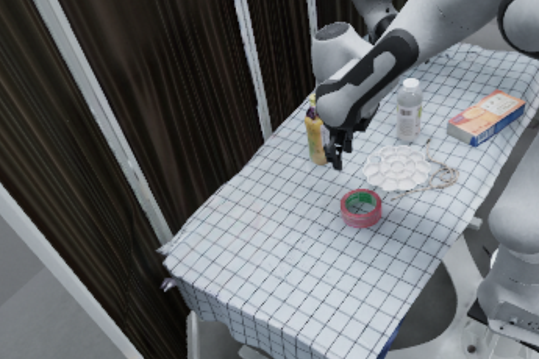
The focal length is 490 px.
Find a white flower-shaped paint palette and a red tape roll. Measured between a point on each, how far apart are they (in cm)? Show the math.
White flower-shaped paint palette: at (397, 169), depth ≈ 134.8 cm
Red tape roll: at (358, 222), depth ≈ 122.5 cm
Offset in the image plane ≈ 20.2 cm
Depth offset = 134.8 − 122.5 = 12.3 cm
Distance = √(offset in the image plane² + depth offset²) = √(20.2² + 12.3²) = 23.7 cm
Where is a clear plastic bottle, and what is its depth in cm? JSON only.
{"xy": [406, 99], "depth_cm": 129.6}
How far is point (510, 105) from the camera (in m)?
1.365
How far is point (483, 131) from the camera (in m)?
1.321
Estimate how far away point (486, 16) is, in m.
0.657
